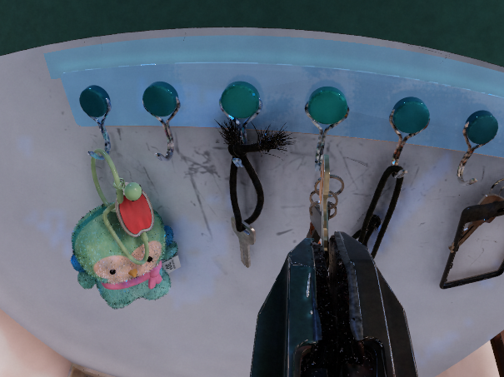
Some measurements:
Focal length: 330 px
**Question:** Is the teal plush keychain at pixel (102, 253) less than 20 centimeters away from the gripper tips or not?
**Answer:** Yes.

**Question:** Quick one: lateral offset from the jaws to the black framed card holder at pixel (470, 250)?
**Answer:** Right by 12.5 centimeters.

**Question:** How far forward must the end effector still travel before its fingertips draw even with the black framed card holder at pixel (470, 250)?
**Answer:** 8.4 centimeters.

